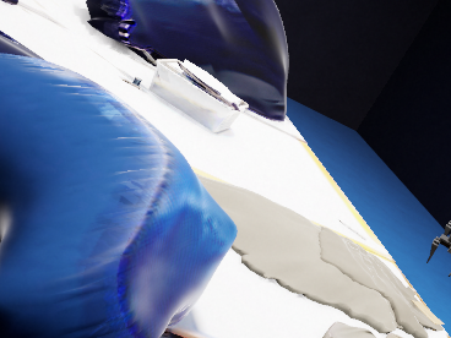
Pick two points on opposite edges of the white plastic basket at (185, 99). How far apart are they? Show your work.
Actual span ≈ 37.6 cm
Opposite edges: (155, 71), (235, 120)
Apparent span = √((235 − 155)² + (120 − 71)²) = 94 px
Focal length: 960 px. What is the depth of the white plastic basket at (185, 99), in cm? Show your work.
Distance from the camera = focal length × actual span ÷ apparent span = 960 × 37.6 ÷ 94 = 384.0 cm
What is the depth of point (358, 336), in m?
2.408
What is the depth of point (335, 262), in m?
2.727
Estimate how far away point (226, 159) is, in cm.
342.8
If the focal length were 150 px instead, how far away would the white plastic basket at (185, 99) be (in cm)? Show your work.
Distance from the camera = focal length × actual span ÷ apparent span = 150 × 37.6 ÷ 94 = 60.0 cm
